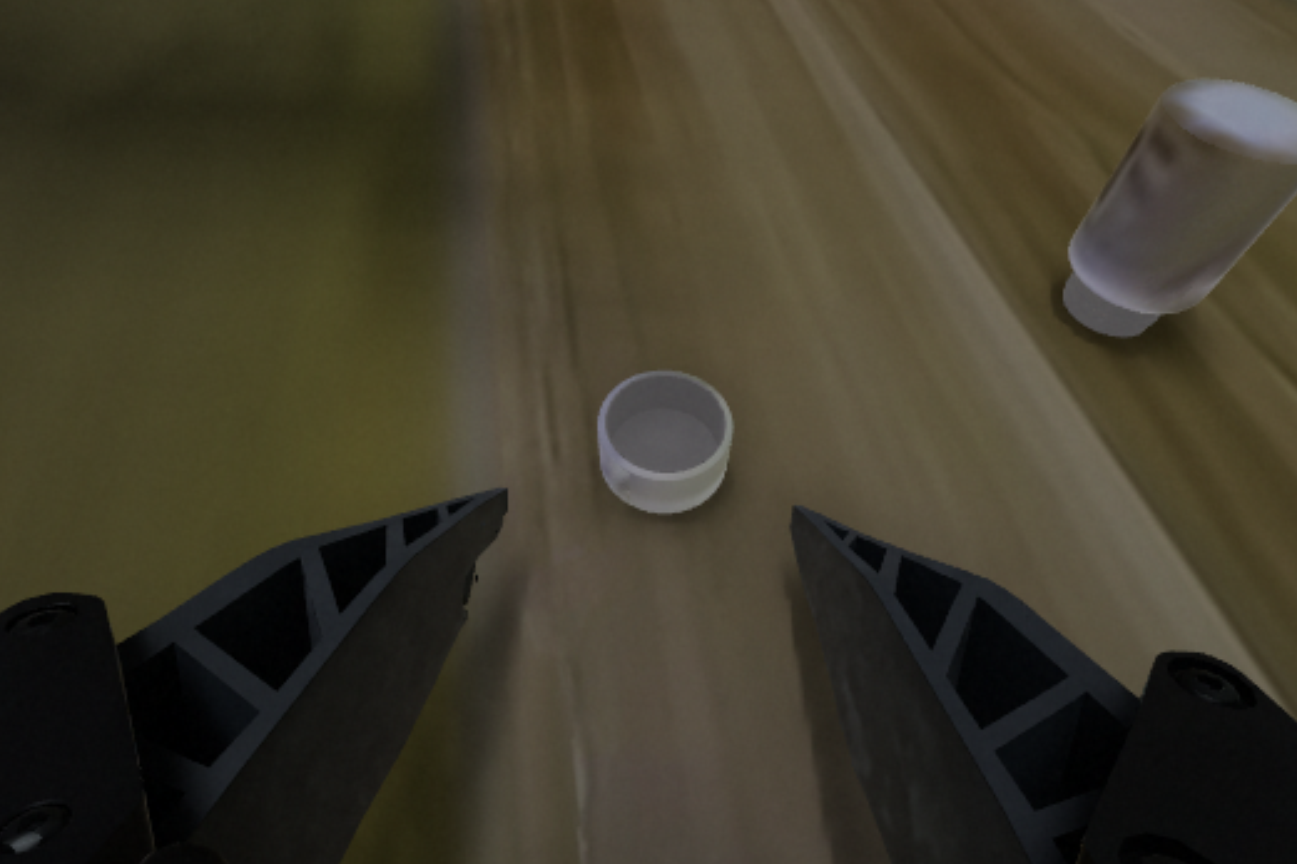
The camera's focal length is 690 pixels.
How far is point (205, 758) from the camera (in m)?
0.066
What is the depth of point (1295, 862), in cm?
4.2
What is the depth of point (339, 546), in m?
0.085
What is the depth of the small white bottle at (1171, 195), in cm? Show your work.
True size ≈ 3.3 cm
Edges: (1125, 154), (1240, 256)
Apparent size = √((1240 − 1125)² + (256 − 154)²) = 154 px
Depth = focal length × true size / apparent size = 690 × 3.3 / 154 = 14.8 cm
